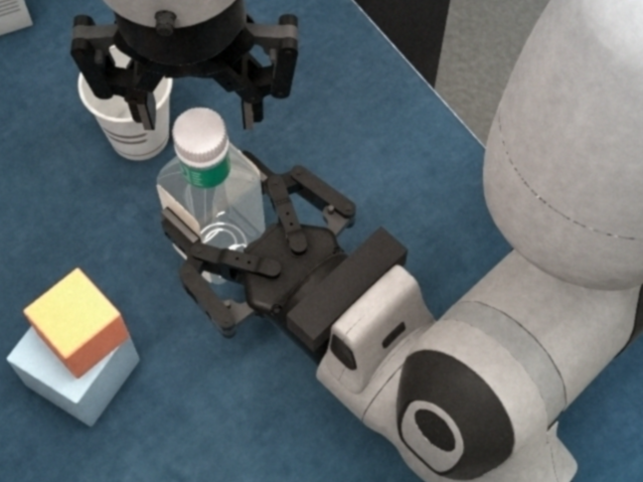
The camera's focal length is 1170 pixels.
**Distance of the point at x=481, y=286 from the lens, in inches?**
29.3 in

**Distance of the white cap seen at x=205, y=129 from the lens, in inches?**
31.1 in

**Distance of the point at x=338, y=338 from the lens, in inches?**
30.1 in

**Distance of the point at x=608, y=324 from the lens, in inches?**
28.7 in

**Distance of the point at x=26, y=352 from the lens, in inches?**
34.2 in

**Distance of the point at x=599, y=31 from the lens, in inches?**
16.9 in

